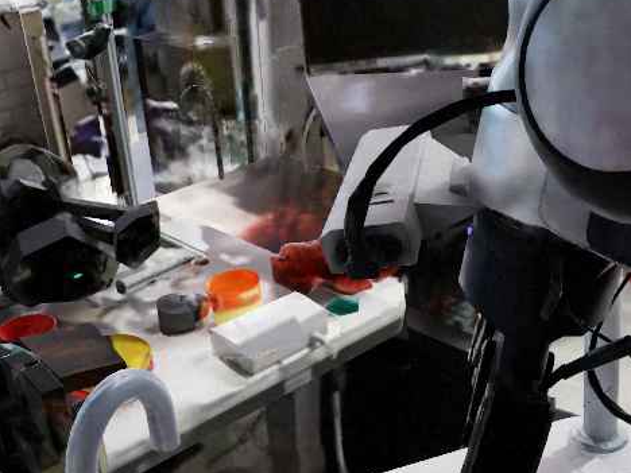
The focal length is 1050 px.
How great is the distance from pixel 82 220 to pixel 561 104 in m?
1.46

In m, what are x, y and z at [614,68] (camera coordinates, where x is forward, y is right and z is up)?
(0.320, 0.088, 0.050)

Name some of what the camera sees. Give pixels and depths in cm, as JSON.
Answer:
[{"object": "tap spout", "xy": [100, 403], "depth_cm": 63.1}]

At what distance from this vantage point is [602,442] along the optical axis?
0.80 metres

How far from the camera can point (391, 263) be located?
0.45 metres

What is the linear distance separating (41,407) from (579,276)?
2.868 ft

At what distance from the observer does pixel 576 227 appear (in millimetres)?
454

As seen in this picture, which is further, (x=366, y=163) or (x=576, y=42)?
(x=366, y=163)

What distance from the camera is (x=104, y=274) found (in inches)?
66.72

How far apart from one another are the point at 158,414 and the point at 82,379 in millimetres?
691

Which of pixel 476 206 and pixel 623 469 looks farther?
pixel 623 469

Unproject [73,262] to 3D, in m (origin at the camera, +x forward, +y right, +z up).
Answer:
(1.650, -0.384, -0.040)

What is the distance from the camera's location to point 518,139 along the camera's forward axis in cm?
46.2

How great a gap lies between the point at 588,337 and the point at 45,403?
0.68 meters

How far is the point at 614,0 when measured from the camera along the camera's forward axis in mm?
319

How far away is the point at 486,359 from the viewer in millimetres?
525

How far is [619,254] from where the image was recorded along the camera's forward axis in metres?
0.44
